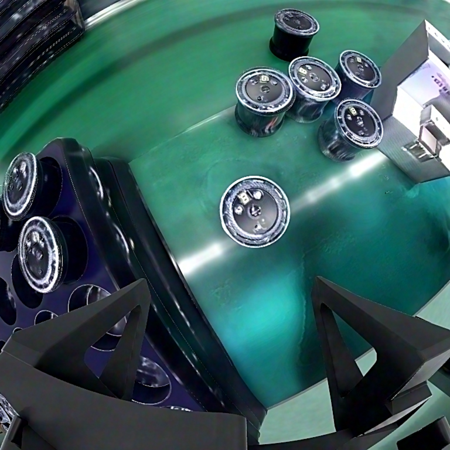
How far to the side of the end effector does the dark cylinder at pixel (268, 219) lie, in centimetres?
Right by 3.8 cm.

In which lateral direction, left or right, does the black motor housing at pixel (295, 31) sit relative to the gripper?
Right.

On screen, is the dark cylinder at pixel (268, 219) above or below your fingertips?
Above.

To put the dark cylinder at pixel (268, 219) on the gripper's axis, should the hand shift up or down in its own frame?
Down.

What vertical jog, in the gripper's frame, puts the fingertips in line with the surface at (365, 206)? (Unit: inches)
Down by 0.7 in.

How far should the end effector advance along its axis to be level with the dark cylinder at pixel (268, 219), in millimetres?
115 mm.

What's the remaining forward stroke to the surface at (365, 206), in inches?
7.4 in.

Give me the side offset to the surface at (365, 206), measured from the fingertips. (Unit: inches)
Right by 8.0 in.

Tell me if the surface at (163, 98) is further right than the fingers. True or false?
False.

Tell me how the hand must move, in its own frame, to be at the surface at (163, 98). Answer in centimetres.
Left by 10.4 cm, up by 13.0 cm and forward by 26.6 cm.

